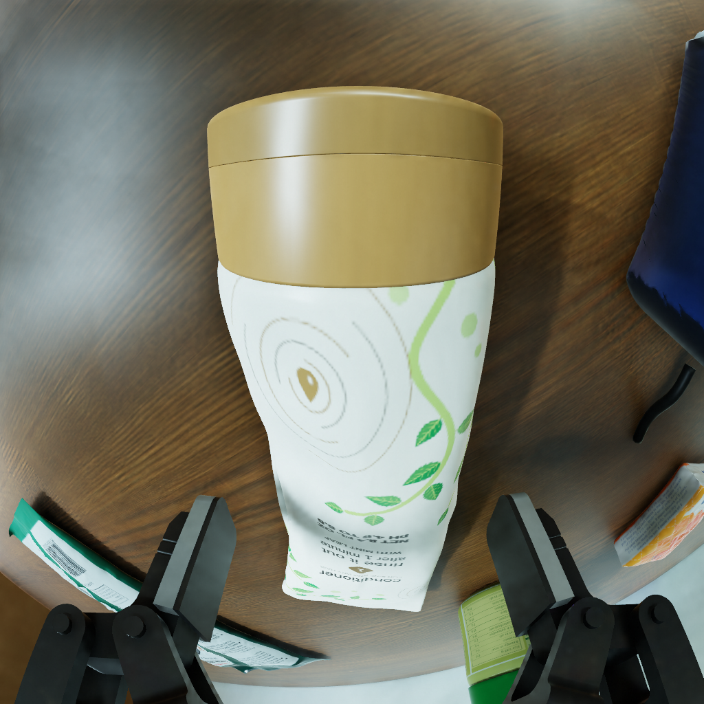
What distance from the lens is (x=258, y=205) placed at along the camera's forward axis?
3.6 centimetres

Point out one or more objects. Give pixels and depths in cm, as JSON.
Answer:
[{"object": "orange tissue pack", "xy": [683, 487], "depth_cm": 11.4}, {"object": "white tube", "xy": [370, 416], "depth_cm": 4.9}]

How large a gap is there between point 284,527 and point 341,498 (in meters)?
0.08

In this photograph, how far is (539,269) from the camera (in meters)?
0.08

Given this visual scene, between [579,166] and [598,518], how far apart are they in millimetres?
173

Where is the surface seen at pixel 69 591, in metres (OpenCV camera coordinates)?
(-0.328, 0.279, 0.237)

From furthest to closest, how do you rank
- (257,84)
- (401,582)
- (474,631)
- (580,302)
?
(474,631), (401,582), (580,302), (257,84)

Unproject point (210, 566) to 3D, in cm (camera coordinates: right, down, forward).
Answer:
(-3.6, 5.4, 7.1)

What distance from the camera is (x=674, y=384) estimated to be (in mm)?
86

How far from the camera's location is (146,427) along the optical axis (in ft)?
0.36

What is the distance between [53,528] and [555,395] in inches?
10.69

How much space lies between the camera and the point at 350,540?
85 millimetres

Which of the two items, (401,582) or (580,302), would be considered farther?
(401,582)

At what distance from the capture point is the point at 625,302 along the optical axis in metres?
0.09

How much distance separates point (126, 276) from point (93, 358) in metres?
0.04

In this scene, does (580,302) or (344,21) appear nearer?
(344,21)

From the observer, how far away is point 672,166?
0.06m

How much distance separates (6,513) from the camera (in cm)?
16.7
